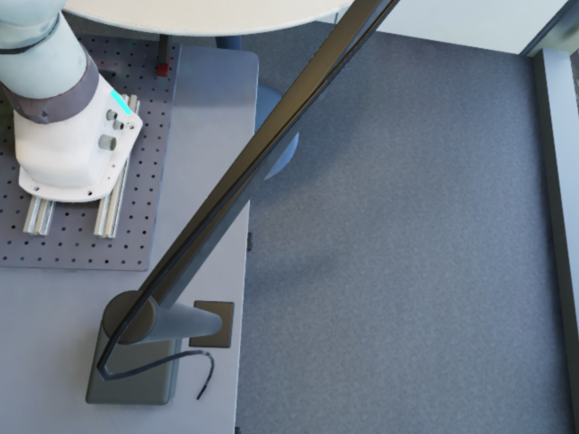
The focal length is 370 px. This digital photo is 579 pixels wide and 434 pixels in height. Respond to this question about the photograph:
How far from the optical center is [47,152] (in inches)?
21.96

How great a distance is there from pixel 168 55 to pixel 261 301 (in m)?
1.020

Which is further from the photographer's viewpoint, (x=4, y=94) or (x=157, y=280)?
(x=4, y=94)

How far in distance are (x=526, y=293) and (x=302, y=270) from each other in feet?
3.179

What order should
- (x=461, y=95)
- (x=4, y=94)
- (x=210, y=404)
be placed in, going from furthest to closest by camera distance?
(x=461, y=95), (x=4, y=94), (x=210, y=404)

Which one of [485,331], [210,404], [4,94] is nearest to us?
[210,404]

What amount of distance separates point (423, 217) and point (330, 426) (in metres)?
0.914

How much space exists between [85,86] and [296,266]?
1130 mm

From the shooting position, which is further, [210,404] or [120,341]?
[210,404]

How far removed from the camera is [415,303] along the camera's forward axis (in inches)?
60.53

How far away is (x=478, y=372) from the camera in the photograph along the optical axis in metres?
1.480

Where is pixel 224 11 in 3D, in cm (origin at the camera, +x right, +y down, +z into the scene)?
(-9.5, -30.3, 54.3)

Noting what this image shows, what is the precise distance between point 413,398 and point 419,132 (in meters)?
1.157

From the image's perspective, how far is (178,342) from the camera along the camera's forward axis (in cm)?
57.5

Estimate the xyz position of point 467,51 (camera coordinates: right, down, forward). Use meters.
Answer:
(0.949, -0.882, 1.915)

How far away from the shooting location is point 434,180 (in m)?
1.695

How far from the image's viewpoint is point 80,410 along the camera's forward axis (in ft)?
1.883

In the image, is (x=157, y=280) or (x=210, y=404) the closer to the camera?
(x=157, y=280)

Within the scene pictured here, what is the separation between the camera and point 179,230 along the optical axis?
659 mm

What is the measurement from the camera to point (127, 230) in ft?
2.099

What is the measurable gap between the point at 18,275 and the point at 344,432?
3.996 ft

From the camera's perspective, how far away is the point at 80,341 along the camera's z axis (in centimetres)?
59.9

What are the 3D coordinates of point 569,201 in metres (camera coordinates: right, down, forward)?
(1.260, -0.068, 1.628)
